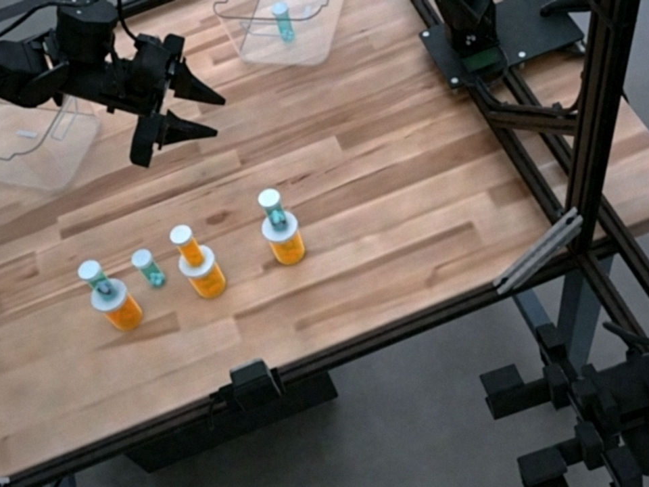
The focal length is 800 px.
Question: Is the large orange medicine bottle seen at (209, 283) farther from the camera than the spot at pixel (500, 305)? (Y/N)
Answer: N

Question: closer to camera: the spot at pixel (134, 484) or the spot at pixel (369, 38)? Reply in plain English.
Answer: Between the spot at pixel (134, 484) and the spot at pixel (369, 38), the lens is nearest to the spot at pixel (369, 38).

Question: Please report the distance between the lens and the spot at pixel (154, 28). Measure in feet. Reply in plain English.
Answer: In camera coordinates, the spot at pixel (154, 28) has a depth of 4.5 feet.

